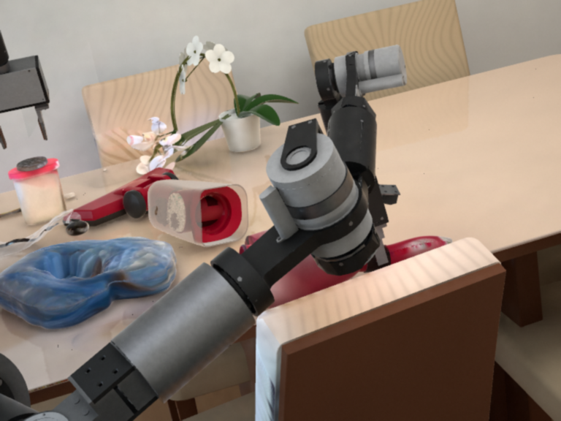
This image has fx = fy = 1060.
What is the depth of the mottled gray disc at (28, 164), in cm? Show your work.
True size: about 6.1 cm
Edges: (16, 167), (47, 160)
Size in the image = sqrt((47 - 16)^2 + (167 - 160)^2) = 32 px
Depth = focal length * true size / size in the image = 1060 * 6.1 / 32 = 202.1 cm
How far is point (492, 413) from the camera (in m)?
2.24
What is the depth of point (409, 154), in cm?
214.9
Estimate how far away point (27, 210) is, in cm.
212.6
